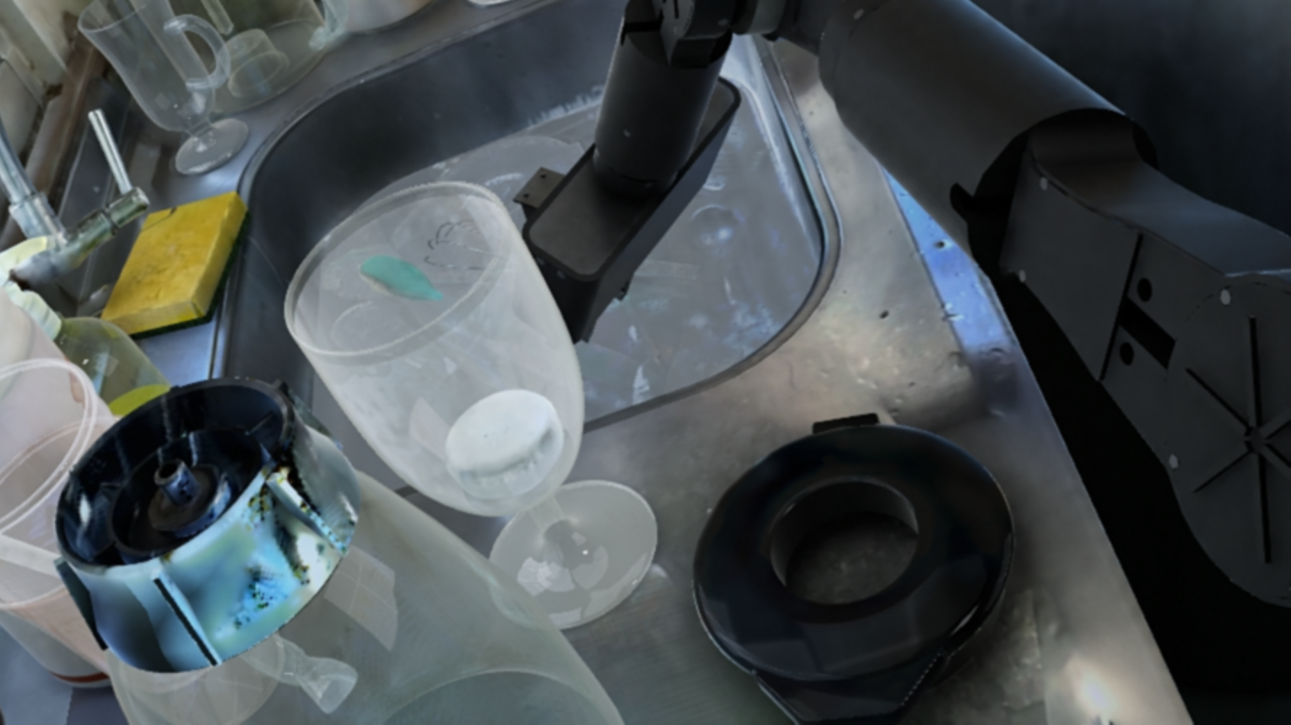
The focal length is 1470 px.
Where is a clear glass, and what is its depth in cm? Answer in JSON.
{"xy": [459, 409], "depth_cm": 53.1}
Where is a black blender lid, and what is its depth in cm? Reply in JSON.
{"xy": [860, 686], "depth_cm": 51.9}
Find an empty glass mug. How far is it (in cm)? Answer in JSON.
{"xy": [142, 2], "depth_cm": 102.5}
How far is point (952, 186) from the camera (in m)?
0.428
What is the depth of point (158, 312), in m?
0.905
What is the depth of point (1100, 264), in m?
0.379
